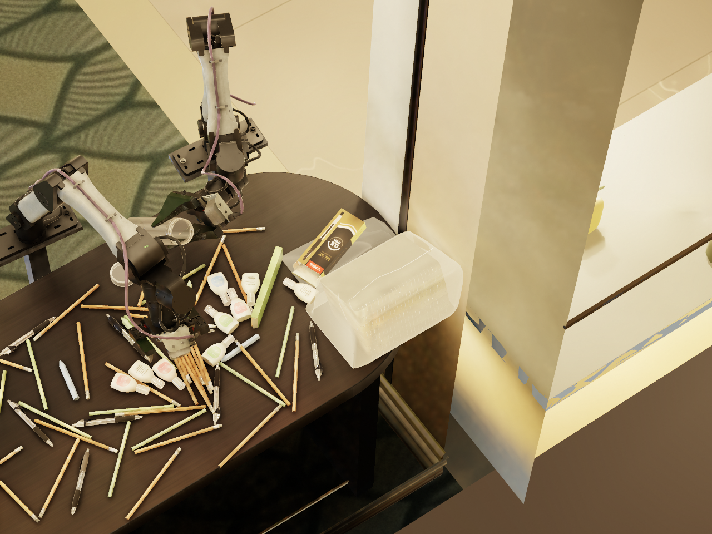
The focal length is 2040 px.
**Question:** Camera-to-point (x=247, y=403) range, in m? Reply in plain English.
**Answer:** 4.22 m.

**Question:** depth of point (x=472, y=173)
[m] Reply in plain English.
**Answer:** Close to 3.95 m.

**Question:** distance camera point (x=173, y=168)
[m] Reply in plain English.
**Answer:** Point (x=173, y=168) sits about 5.44 m away.

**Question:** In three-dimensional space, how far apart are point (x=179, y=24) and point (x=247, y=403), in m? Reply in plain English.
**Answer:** About 1.78 m.

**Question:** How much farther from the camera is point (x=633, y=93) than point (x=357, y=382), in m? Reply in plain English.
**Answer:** Around 1.37 m, I think.

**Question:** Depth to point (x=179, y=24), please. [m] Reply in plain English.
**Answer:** That's 5.70 m.

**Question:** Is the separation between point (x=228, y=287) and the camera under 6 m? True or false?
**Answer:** True.

